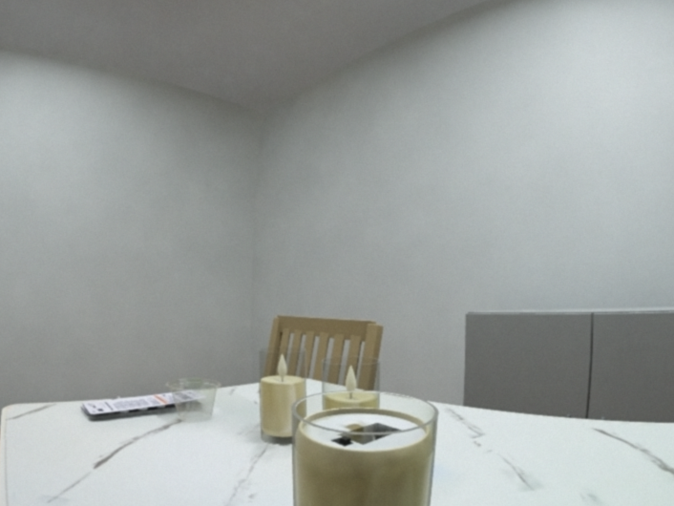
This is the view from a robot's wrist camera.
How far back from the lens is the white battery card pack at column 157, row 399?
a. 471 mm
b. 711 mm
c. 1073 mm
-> a
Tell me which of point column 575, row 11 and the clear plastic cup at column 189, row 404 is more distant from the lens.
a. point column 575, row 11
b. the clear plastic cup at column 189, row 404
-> a
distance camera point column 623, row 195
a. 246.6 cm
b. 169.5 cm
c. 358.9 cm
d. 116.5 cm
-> d
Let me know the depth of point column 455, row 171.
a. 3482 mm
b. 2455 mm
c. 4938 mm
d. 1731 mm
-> d
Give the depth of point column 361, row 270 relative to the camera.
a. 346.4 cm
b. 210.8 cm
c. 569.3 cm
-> b
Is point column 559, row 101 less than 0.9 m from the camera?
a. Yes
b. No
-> b
